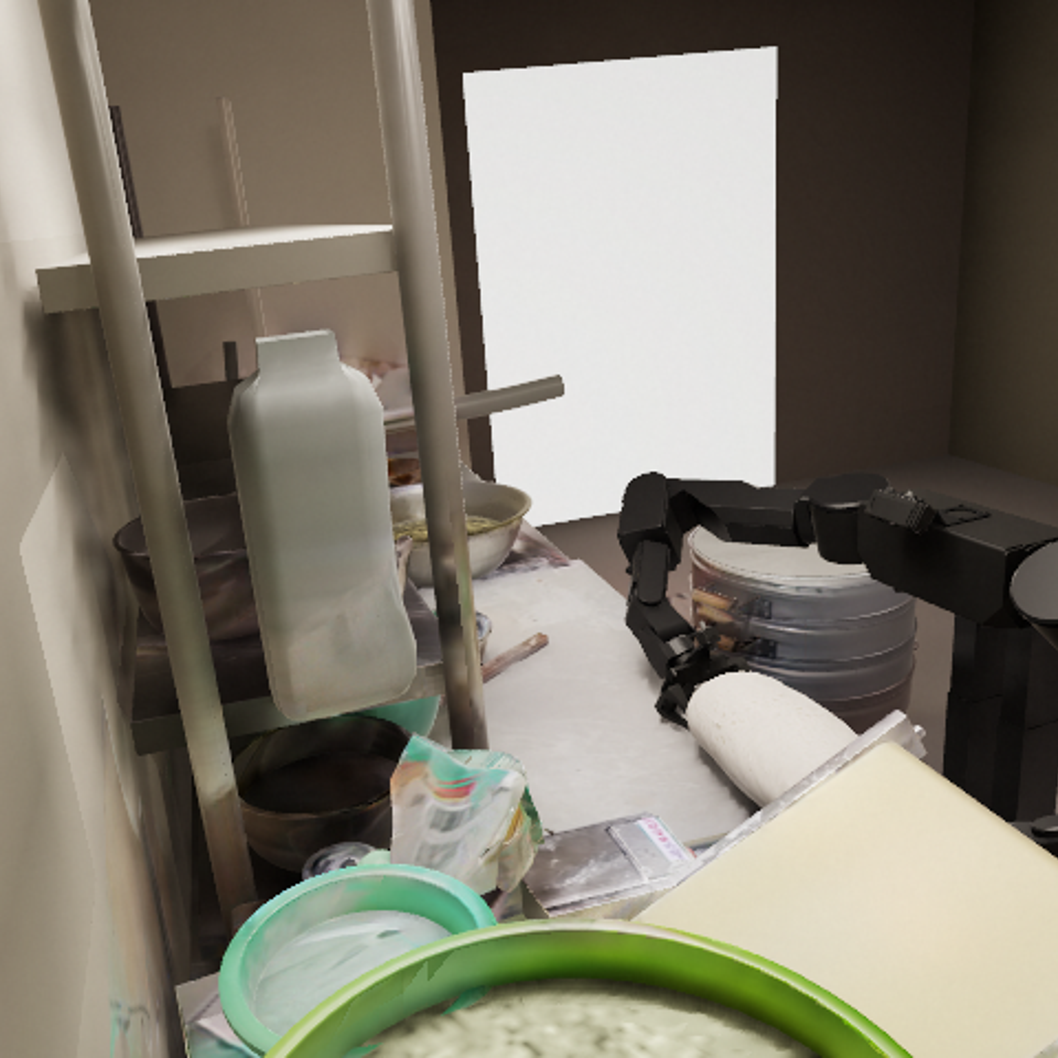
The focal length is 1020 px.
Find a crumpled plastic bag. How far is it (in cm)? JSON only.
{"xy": [437, 801], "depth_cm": 94.9}
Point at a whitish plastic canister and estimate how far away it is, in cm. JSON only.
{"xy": [289, 505], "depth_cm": 95.9}
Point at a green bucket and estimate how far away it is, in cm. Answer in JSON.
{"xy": [371, 891], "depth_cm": 86.3}
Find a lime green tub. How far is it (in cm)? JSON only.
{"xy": [812, 1019], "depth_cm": 64.0}
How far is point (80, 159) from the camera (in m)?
0.90
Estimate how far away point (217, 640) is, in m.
1.25
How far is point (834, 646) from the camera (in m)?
2.25
